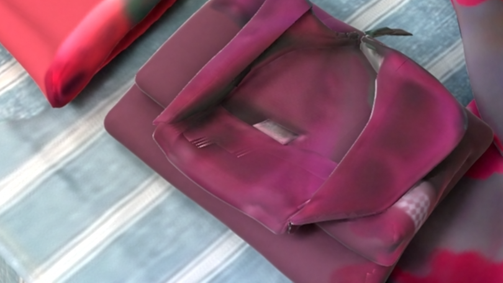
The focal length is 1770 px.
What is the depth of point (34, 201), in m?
1.401
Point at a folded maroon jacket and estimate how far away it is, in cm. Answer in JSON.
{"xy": [318, 100], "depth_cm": 137.1}
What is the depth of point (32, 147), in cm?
142.7
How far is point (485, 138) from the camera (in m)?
1.395
